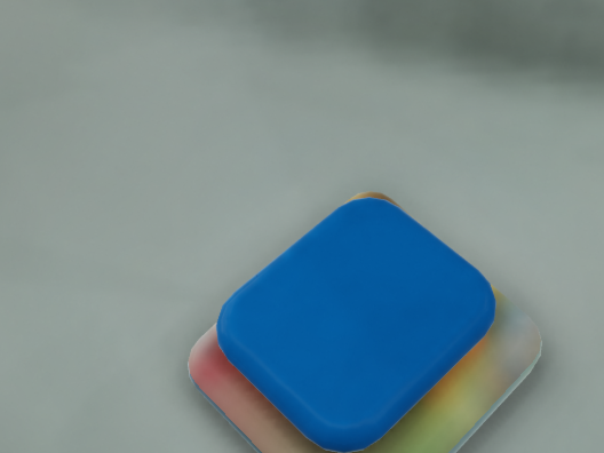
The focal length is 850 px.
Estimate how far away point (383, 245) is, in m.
0.352
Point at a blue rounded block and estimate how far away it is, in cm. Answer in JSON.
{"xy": [335, 327], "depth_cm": 33.2}
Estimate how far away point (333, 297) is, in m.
0.339
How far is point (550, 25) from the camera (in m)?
0.441
